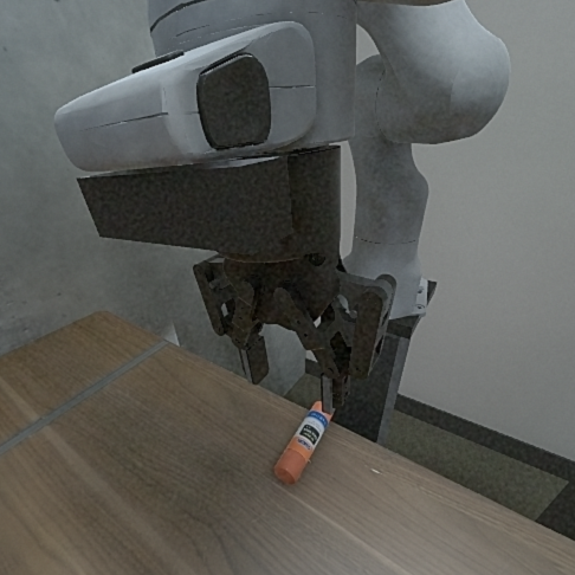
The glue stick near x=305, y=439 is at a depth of 13.2 inches.
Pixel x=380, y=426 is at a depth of 25.8 inches.
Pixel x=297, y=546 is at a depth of 10.3 inches.
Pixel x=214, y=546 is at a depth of 10.3 inches.
